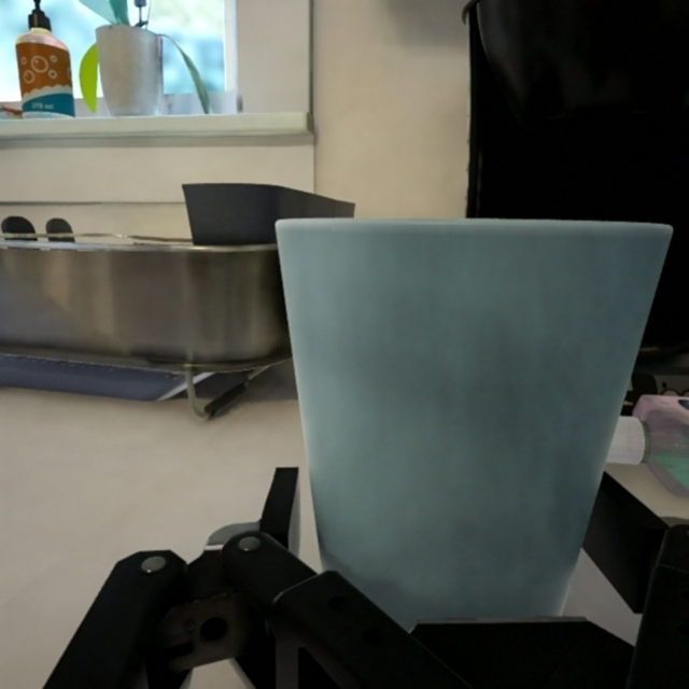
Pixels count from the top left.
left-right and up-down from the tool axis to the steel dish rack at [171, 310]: 13.3 cm left; 2.9 cm up
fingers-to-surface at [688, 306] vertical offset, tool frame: 2.0 cm up
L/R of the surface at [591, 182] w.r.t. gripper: Right
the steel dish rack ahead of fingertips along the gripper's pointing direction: 17.5 cm
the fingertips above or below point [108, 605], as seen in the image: Above
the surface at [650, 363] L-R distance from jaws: 17.8 cm right
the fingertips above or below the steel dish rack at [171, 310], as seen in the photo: Below
